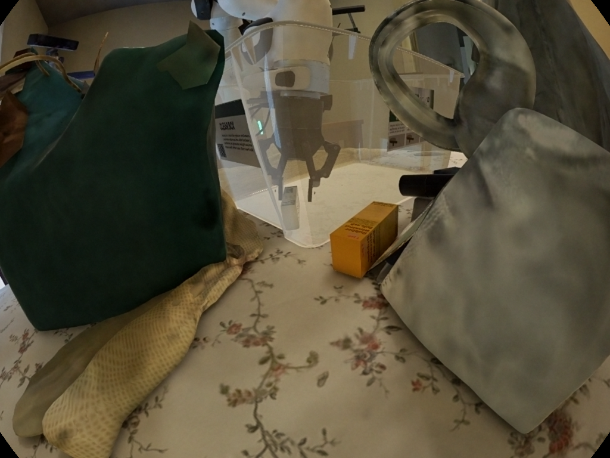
Seen from the camera, which is farther off, the beige cloth at (153, 337) or the spot at pixel (394, 117)? Tell me briefly. I think the spot at pixel (394, 117).
Which sits in front relative to the camera, the spot at pixel (216, 358) or the small orange box at (352, 242)? Tell me briefly. I'd say the spot at pixel (216, 358).
Order the spot at pixel (523, 390) and the spot at pixel (35, 220) by distance to the camera: which is closest? Tell me briefly. That would be the spot at pixel (523, 390).
Estimate the distance between the camera and the spot at pixel (211, 457). Answer in millimetres. Tell me briefly. Looks like 106 millimetres.
Is it more than 60 millimetres from the camera to the spot at pixel (385, 61)? yes
Could you estimate how far the spot at pixel (417, 433) is from the camera? Answer in millimetres. Tell me briefly. Estimated at 111 millimetres.
